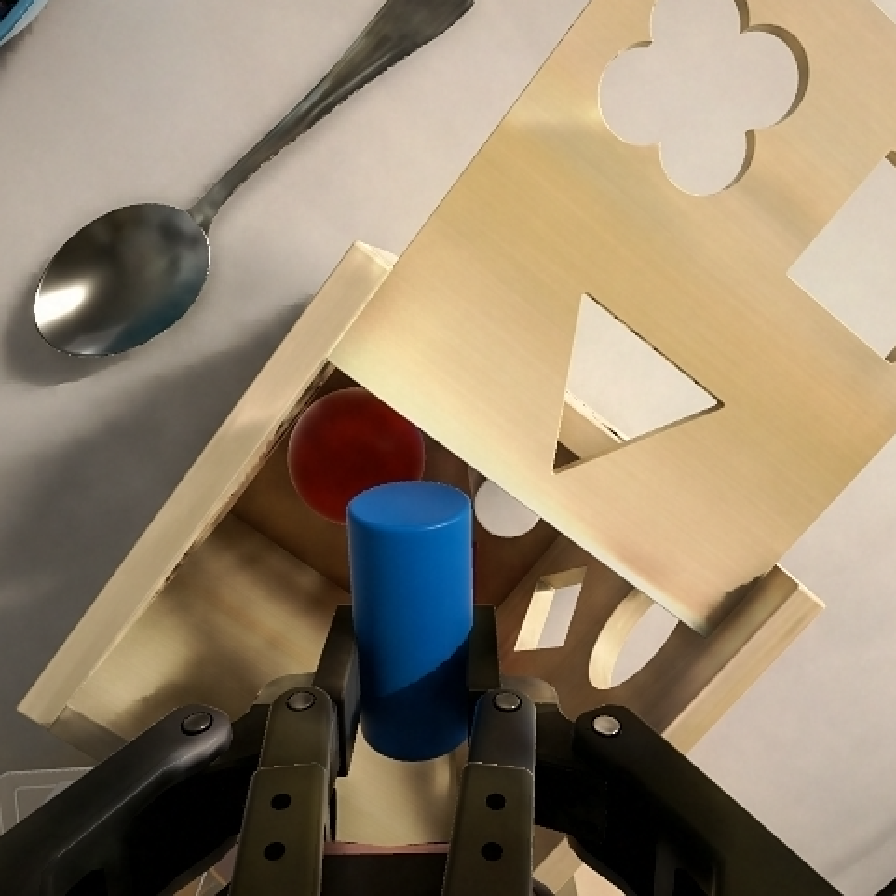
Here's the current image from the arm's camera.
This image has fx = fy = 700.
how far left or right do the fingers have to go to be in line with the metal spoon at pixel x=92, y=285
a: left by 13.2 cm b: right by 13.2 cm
a
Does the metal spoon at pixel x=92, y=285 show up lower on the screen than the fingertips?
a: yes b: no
b
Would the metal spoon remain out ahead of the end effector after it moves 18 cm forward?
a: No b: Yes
a
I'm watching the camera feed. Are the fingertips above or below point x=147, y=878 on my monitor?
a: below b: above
b
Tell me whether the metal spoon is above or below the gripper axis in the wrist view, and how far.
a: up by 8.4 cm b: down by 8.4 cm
a
